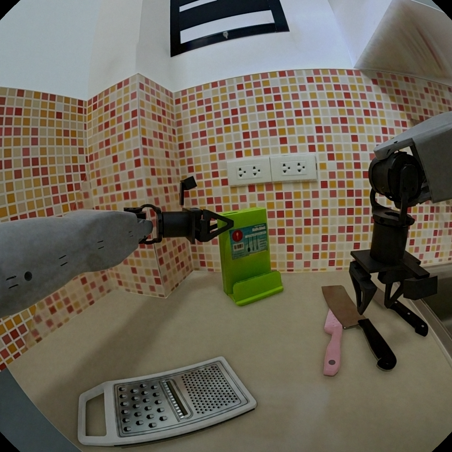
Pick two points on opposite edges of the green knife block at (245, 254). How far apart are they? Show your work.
Actual span ≈ 21.9 cm
Edge pixels: (236, 210), (255, 301)
Span in the image = √((255 − 236)² + (301 − 210)²) = 93 px
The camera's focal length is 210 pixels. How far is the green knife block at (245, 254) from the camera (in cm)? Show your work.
Depth = focal length × actual span / span in the image = 210 × 21.9 / 93 = 49.5 cm
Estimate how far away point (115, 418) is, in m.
0.162
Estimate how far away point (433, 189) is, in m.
0.165
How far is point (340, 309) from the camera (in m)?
0.375
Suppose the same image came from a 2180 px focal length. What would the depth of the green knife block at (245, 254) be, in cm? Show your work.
Depth = focal length × actual span / span in the image = 2180 × 21.9 / 93 = 513.4 cm
